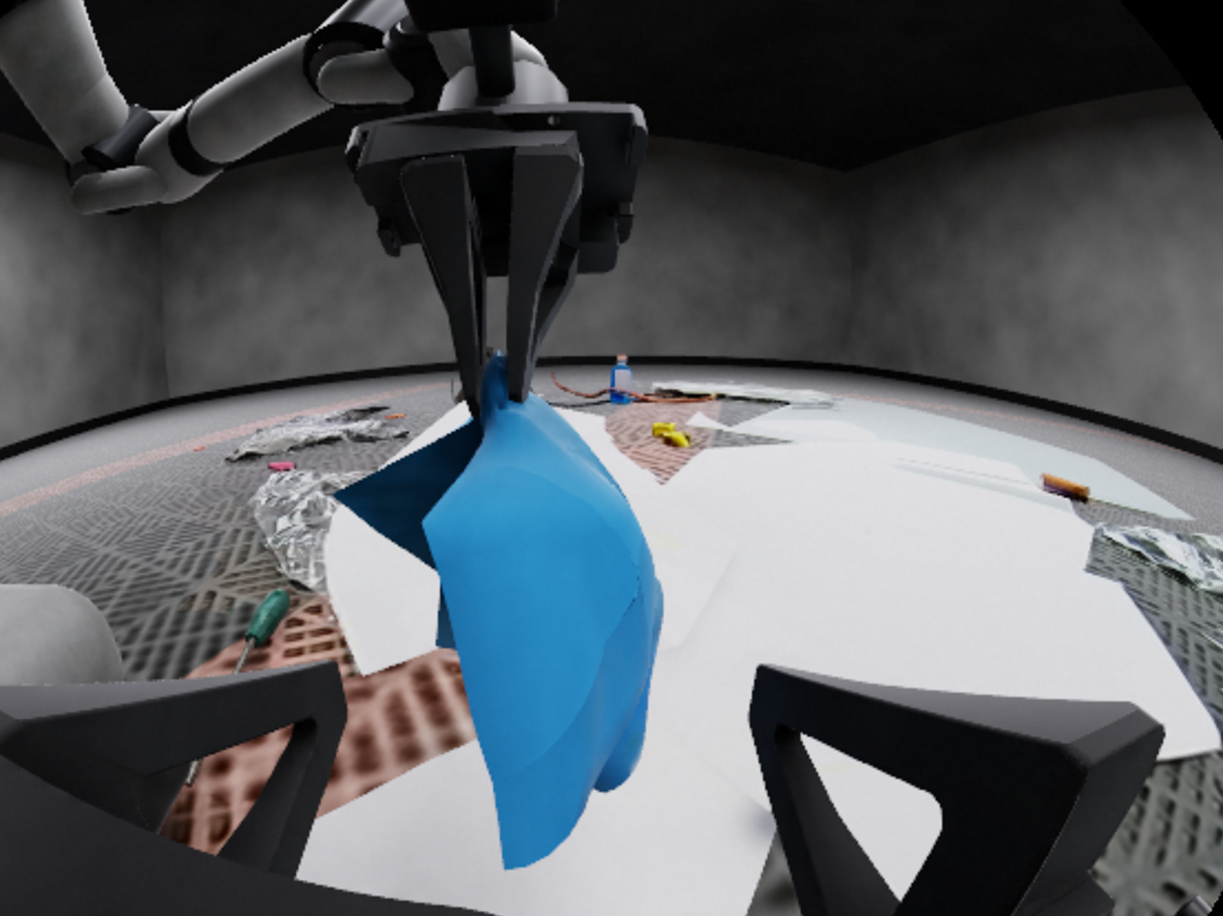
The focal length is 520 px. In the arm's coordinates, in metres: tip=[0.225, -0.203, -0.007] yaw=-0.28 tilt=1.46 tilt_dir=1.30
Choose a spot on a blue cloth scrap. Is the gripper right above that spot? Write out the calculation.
Blue cloth scrap: pixel (529, 518)
Where the gripper would land: (550, 783)
Error right in the picture ≈ -0.003 m
Error up in the picture ≈ 0.017 m
Picture right, in the arm's axes = (cos(yaw), sin(yaw)) = (cos(-0.28), sin(-0.28)) = (0.961, -0.276)
Picture up, in the arm's axes = (-sin(yaw), cos(yaw)) = (0.276, 0.961)
Move = error right · picture right + error up · picture up = -0.003 · (0.961, -0.276) + 0.017 · (0.276, 0.961) = (0.002, 0.017) m
New position = tip + move = (0.225, -0.203) + (0.002, 0.017) = (0.227, -0.186) m
Distance to move = √(0.002² + 0.017²) = 0.017 m
Lined up (within 0.02 m)? 0.017 < 0.02, so yes
